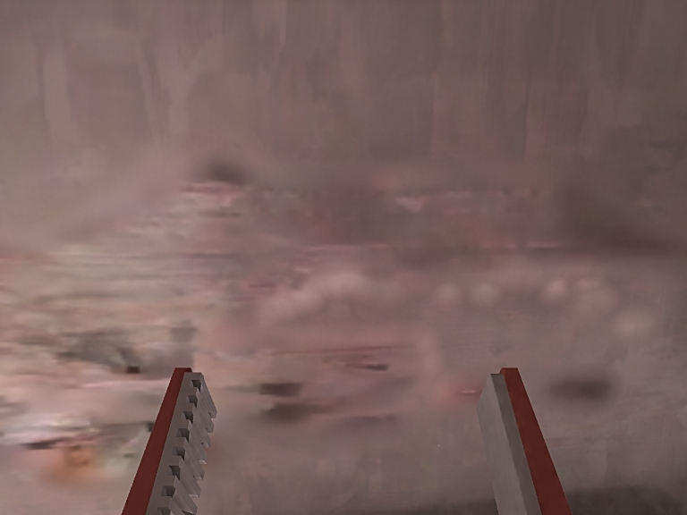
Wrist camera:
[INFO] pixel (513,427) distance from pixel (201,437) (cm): 7.4
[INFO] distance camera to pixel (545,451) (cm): 9.9
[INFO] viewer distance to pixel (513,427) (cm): 10.3
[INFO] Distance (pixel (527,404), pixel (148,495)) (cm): 8.3
